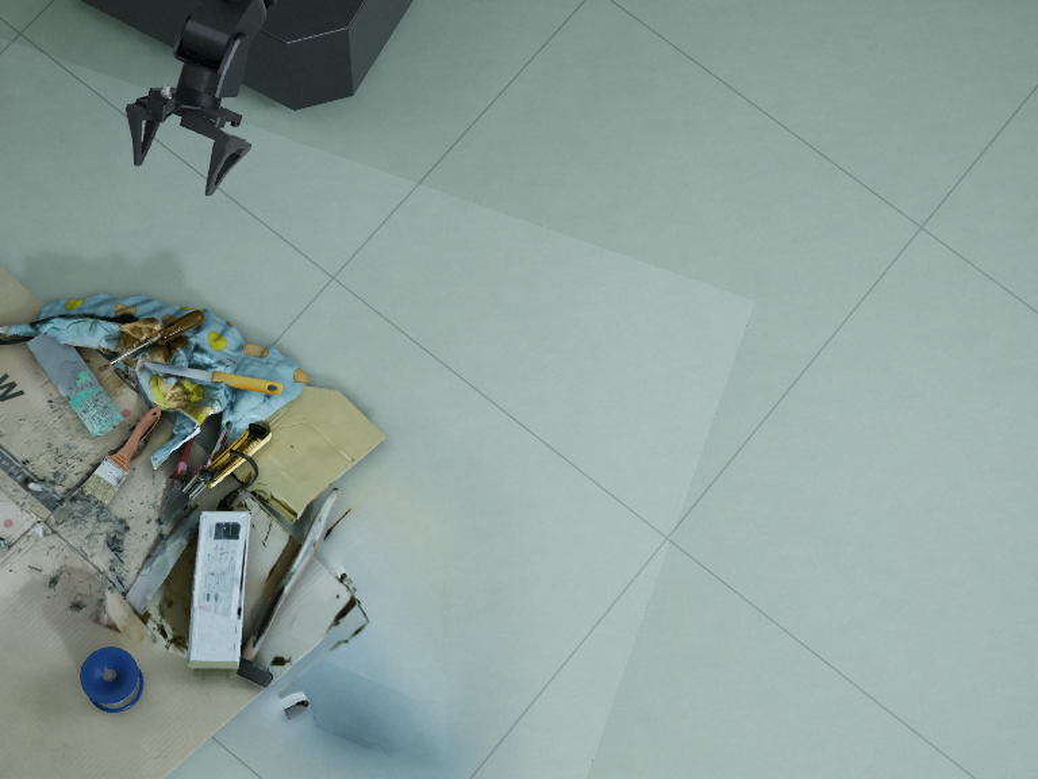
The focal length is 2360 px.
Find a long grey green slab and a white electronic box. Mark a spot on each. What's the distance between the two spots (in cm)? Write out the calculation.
Long grey green slab: pixel (84, 391), depth ≈ 325.1 cm
White electronic box: pixel (226, 543), depth ≈ 316.6 cm
Offset across the image ≈ 28.9 cm
Depth offset = 325.1 − 316.6 = 8.5 cm
Distance = √(offset across the image² + depth offset²) = √(28.9² + 8.5²) = 30.1 cm
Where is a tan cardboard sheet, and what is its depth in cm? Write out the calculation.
Position in the image: (327, 429)
Opposite edges: (254, 496), (351, 404)
Span in the image = √((351 − 254)² + (496 − 404)²) = 134 px
True span ≈ 18.6 cm
Distance = focal length × true span ÷ span in the image = 2360 × 18.6 ÷ 134 = 327.6 cm
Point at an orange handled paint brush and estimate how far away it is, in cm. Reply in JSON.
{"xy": [111, 478], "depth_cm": 322.5}
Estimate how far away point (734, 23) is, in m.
3.502
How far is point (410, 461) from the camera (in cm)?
326.6
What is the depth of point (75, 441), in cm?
324.9
